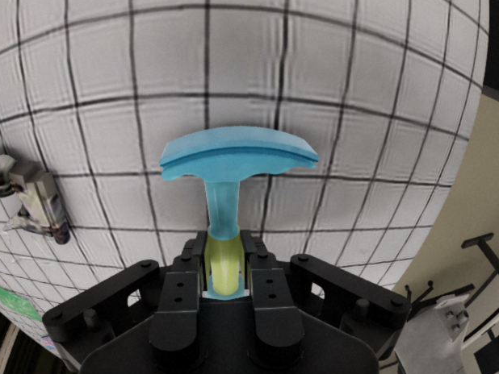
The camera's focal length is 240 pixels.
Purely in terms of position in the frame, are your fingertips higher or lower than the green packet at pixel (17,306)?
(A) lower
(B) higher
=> B
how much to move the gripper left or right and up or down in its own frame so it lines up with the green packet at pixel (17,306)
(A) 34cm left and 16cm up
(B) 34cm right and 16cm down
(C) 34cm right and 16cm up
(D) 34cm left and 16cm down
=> D
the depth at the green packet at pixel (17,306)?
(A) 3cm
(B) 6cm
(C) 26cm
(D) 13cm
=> C
